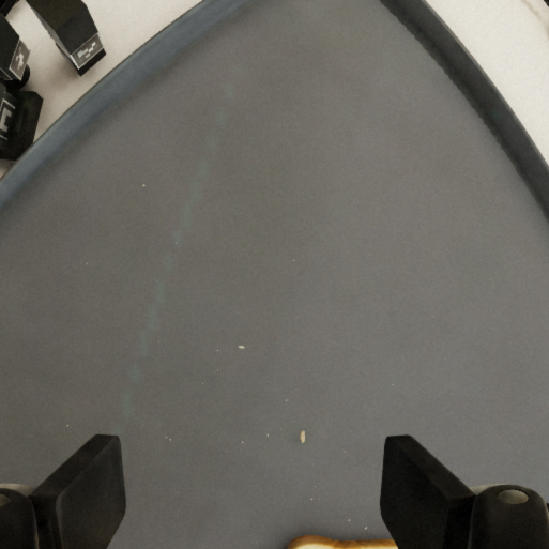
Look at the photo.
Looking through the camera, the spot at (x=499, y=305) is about 27.7 centimetres away.
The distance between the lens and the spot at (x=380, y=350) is 26.3 centimetres.
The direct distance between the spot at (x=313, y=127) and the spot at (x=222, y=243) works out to 8.6 centimetres.
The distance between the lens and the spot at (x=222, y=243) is 24.4 centimetres.
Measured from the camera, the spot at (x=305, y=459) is 26.0 centimetres away.
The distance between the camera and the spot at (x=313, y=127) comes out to 24.9 centimetres.
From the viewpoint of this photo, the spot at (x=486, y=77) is 24.6 centimetres away.
